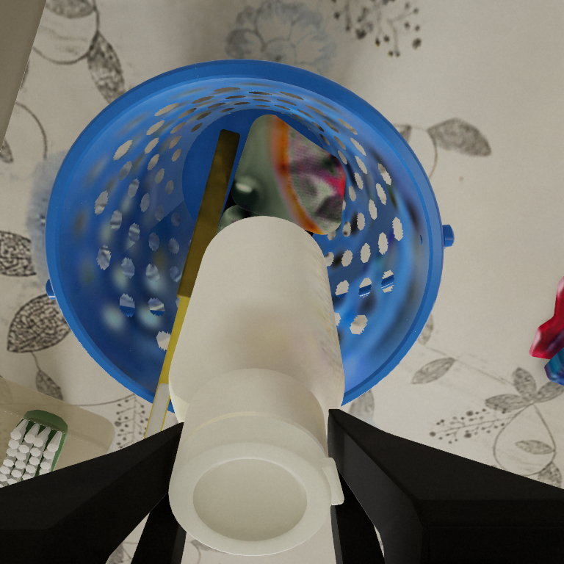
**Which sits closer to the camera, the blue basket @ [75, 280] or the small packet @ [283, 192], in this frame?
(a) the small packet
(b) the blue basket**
(b) the blue basket

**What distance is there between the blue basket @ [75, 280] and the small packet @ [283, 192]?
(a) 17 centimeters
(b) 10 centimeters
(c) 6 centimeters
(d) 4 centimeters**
(b) 10 centimeters

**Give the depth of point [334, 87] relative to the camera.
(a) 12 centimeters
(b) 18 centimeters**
(b) 18 centimeters

